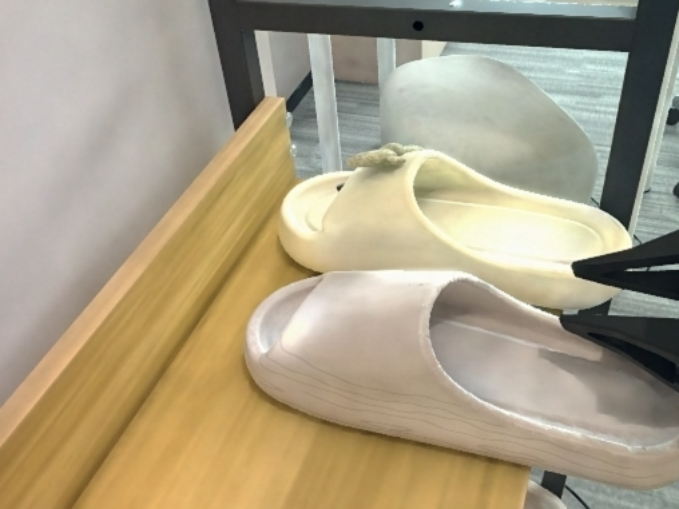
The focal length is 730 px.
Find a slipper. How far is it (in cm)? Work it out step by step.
Position in the image: (552, 378)
Edge pixels: (461, 449), (498, 288)
Apparent span = √((498 - 461)² + (449 - 288)²) = 165 px
Real span ≈ 9.8 cm
Depth = focal length × real span / apparent span = 730 × 9.8 / 165 = 43.4 cm
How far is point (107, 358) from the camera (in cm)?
42.4
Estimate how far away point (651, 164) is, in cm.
186.0
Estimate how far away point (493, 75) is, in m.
1.633
